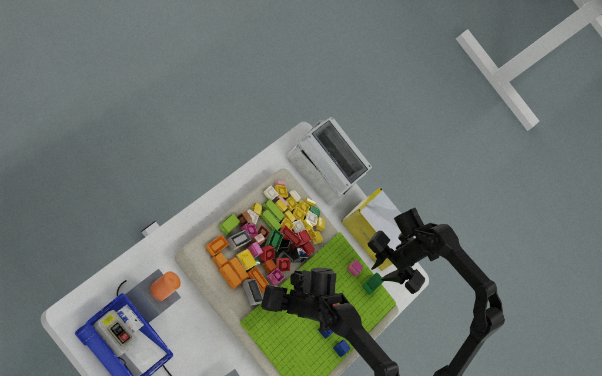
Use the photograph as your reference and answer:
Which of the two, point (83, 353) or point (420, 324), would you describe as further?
point (420, 324)

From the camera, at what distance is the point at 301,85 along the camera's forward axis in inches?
222.83

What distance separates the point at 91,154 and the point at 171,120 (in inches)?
15.54

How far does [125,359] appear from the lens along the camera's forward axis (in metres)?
3.545

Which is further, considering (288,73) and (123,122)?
(288,73)

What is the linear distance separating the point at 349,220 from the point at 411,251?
33.9 centimetres

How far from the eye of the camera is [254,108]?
5438 mm

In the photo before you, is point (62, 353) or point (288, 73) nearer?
point (62, 353)

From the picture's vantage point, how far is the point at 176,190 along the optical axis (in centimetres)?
501.1

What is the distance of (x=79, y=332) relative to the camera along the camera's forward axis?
3.532 meters

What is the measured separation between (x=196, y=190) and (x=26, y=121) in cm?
63.9

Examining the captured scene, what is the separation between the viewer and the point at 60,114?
191.14 inches

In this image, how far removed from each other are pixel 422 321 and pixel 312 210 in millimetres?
1441

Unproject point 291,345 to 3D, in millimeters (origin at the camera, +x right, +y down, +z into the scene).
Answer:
(-25, 402, 3862)

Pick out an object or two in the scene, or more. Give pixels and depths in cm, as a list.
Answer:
- grey electrical enclosure [317,180]: 426.4 cm
- orange long toy brick [234,279]: 384.0 cm

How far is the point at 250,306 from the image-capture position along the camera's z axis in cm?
385.1

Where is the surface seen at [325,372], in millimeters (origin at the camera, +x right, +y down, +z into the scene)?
(64, 474, 3893)

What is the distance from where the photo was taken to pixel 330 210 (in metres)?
4.285
